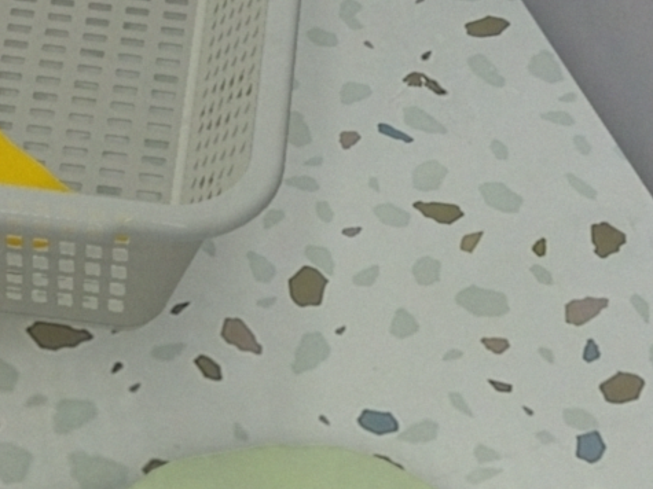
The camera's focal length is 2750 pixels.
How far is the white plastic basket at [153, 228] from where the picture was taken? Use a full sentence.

The estimated depth of the white plastic basket at [153, 228] from the camera is 961 millimeters.

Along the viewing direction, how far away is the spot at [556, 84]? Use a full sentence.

The camera is separated from the spot at [556, 84] by 1183 millimeters.

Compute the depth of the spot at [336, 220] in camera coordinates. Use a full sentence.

The depth at the spot at [336, 220] is 1117 millimeters.

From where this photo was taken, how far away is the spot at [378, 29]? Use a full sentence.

In camera coordinates, the spot at [378, 29] has a depth of 1193 millimeters.

